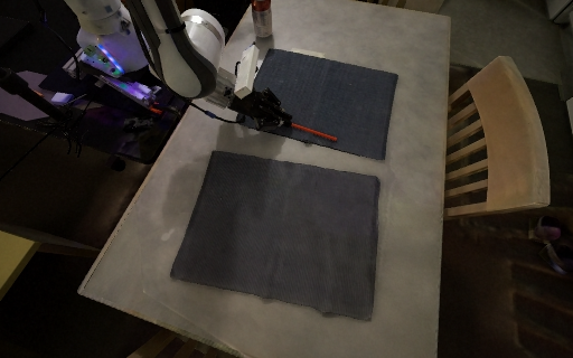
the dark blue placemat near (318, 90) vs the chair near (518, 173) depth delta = 21.7 cm
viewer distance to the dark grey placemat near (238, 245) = 53.2 cm
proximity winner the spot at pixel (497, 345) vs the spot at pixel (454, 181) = the spot at pixel (497, 345)
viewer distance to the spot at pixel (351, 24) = 84.3 cm
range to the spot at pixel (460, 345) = 107.2 cm
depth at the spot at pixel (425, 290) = 49.3 cm
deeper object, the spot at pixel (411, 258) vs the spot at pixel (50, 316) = the spot at pixel (50, 316)
